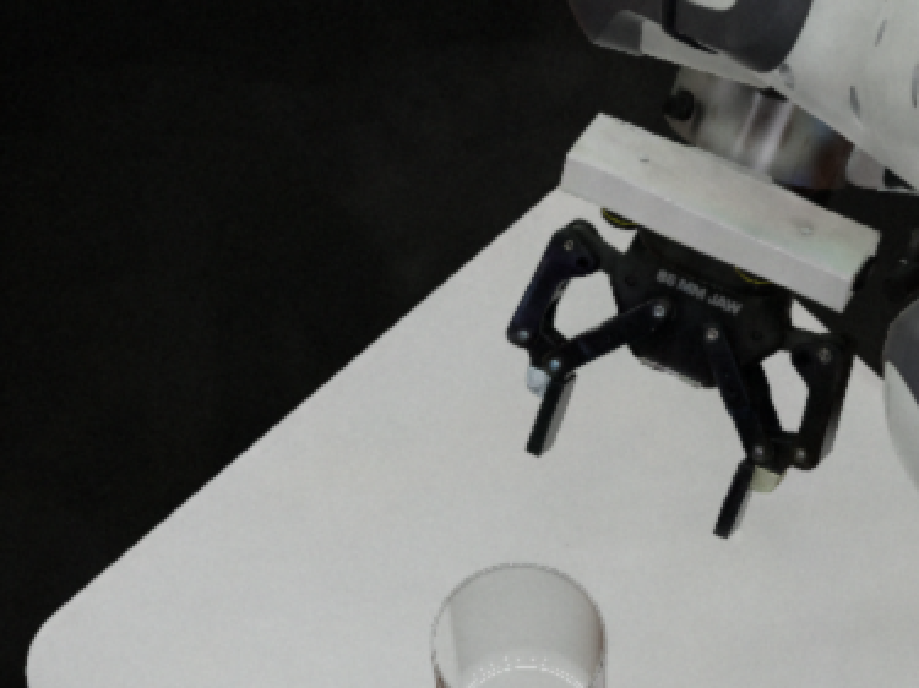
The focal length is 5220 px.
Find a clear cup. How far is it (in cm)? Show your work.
Position in the image: (528, 684)
Edges: (434, 678), (605, 678)
Size in pixels = 605 - 434 = 171 px
True size ≈ 7.9 cm
Depth = focal length × true size / size in pixels = 5220 × 7.9 / 171 = 241.2 cm
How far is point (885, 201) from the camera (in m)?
3.353
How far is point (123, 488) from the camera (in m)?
3.258
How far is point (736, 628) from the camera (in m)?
2.515
